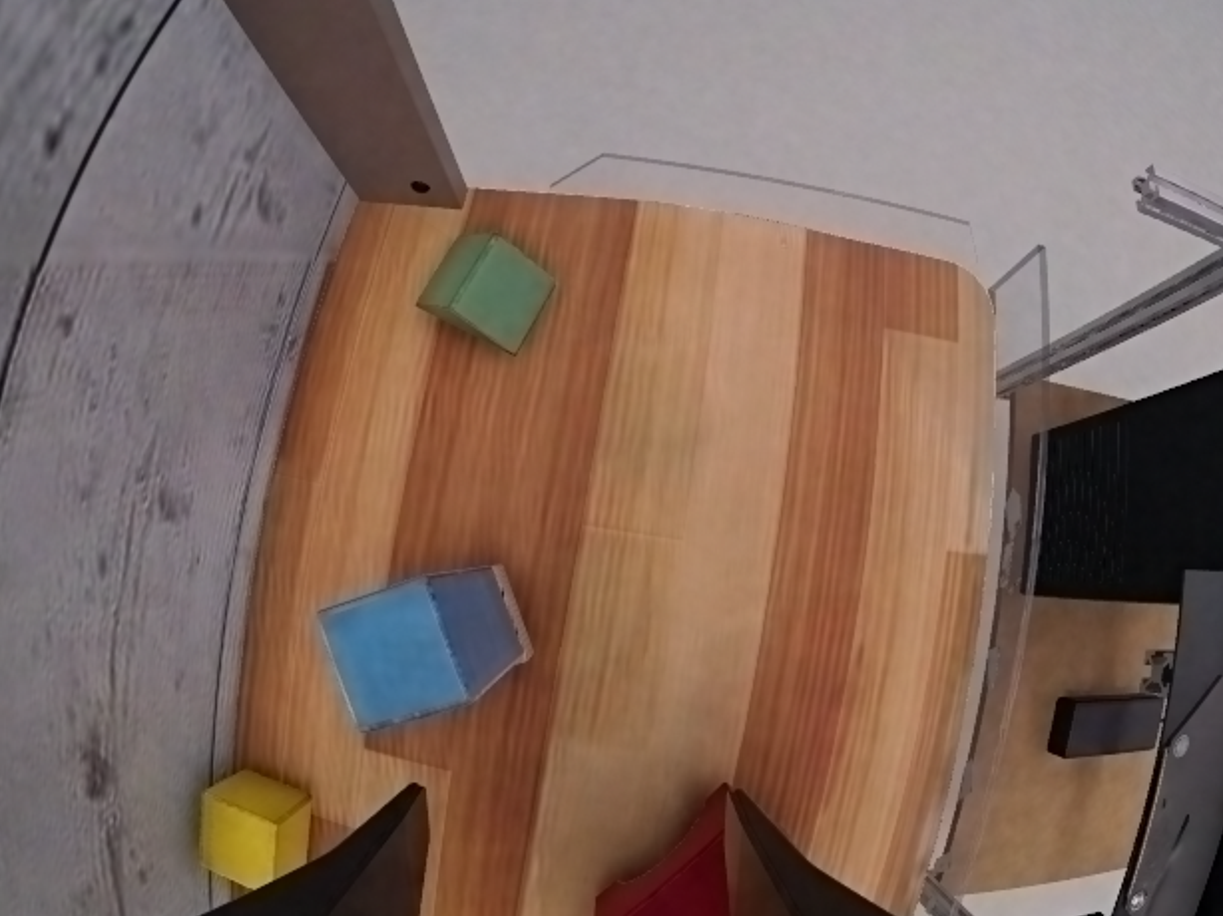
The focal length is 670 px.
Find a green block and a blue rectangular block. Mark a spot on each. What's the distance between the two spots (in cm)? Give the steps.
Green block: pixel (498, 313), depth ≈ 20.6 cm
Blue rectangular block: pixel (453, 646), depth ≈ 12.5 cm
Offset in the image plane ≈ 7.7 cm
Depth offset = 20.6 - 12.5 = 8.1 cm
Distance = sqrt(offset in the image plane^2 + depth offset^2) = sqrt(7.7^2 + 8.1^2) = 11.2 cm
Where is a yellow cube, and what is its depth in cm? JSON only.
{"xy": [238, 813], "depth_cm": 15.5}
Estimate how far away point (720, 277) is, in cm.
21.8
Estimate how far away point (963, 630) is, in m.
0.19
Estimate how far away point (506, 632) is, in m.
0.17
